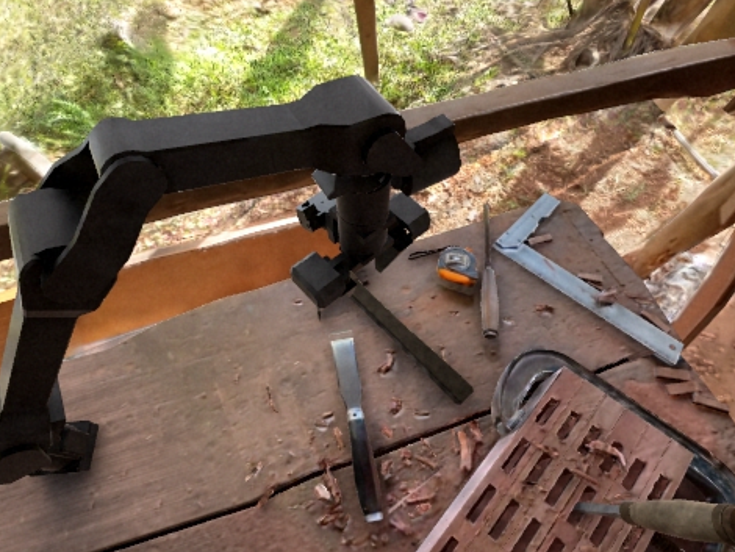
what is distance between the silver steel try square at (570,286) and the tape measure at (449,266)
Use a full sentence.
In the real scene, the silver steel try square at (570,286) and the tape measure at (449,266) are separated by 19.3 cm, point to point.
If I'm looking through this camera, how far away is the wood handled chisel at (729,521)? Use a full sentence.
The distance from the camera to the wood handled chisel at (729,521) comes out to 24.6 cm.
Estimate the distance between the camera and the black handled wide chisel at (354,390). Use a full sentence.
The black handled wide chisel at (354,390) is at a depth of 52.9 cm.
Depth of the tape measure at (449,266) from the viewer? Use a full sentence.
The tape measure at (449,266) lies at roughly 61.2 cm from the camera.
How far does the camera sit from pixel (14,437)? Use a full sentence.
Relative to the camera, pixel (14,437) sits at a depth of 35.7 cm.
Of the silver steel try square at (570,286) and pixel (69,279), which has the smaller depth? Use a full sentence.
Of the silver steel try square at (570,286) and pixel (69,279), the camera is closer to pixel (69,279).
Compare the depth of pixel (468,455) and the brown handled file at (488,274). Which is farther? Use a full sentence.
Of pixel (468,455) and the brown handled file at (488,274), the one with the larger depth is the brown handled file at (488,274).
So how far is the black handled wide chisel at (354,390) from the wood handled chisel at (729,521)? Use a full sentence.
distance from the black handled wide chisel at (354,390) to the wood handled chisel at (729,521) is roughly 37.8 cm
